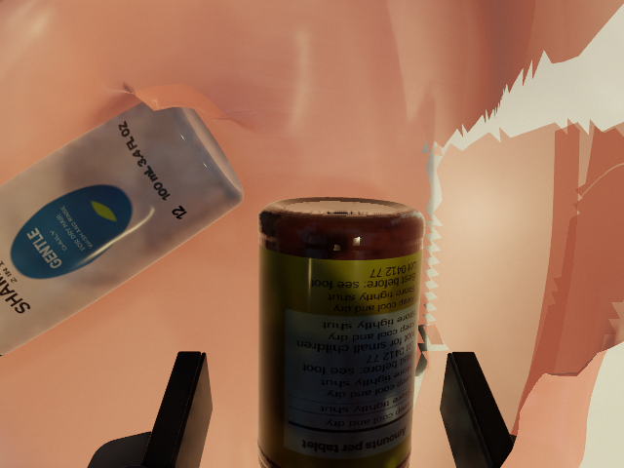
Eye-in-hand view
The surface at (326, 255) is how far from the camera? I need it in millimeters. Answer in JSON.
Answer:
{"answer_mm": 132}
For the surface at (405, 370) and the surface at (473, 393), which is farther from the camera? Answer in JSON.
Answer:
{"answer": "surface at (405, 370)"}
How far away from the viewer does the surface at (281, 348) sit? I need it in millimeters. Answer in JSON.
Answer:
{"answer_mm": 142}
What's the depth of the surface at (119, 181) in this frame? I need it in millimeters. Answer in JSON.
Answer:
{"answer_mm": 151}
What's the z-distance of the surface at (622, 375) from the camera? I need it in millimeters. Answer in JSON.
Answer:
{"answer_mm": 190}
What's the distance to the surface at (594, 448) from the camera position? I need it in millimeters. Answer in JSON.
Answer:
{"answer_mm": 195}
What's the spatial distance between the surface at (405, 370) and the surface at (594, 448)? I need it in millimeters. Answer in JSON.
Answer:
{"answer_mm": 103}
